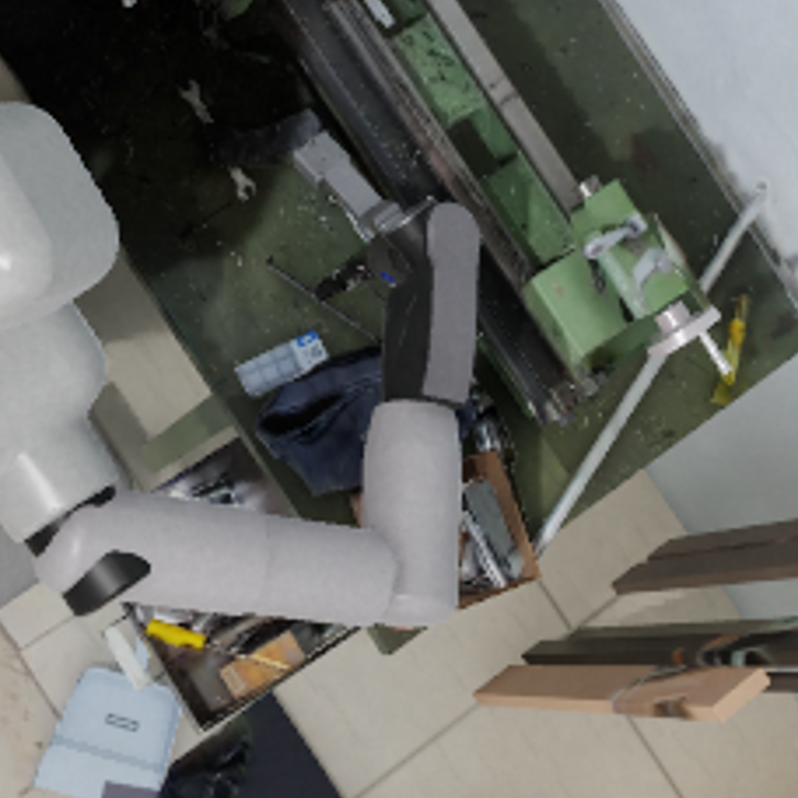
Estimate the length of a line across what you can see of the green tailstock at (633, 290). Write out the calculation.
Actual size: about 15.7 cm
Edges: (556, 342), (685, 256)
Size in pixels = sqrt((685 - 556)^2 + (342 - 256)^2) = 155 px
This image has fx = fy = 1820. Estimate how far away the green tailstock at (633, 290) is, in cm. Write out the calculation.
Depth = focal length * actual size / size in pixels = 1820 * 15.7 / 155 = 184.3 cm
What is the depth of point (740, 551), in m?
2.536
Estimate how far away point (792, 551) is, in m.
2.361
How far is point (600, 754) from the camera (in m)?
2.804
